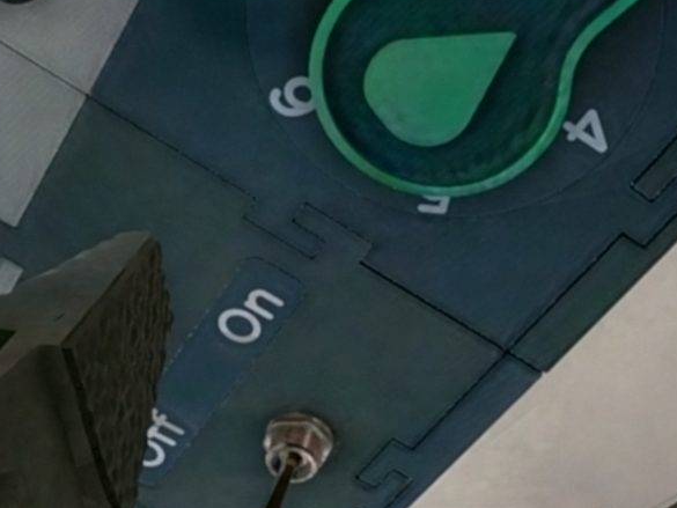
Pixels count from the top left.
- distance camera to the spot at (73, 10): 16.2 centimeters.
- camera depth of the spot at (552, 49): 12.9 centimeters.
- the spot at (422, 399) range from camera: 19.9 centimeters.
- the spot at (613, 275) distance from viewpoint: 17.2 centimeters.
- depth to the spot at (639, 471): 31.4 centimeters.
- farther item, the spot at (569, 398) vs the spot at (368, 181): The spot at (569, 398).
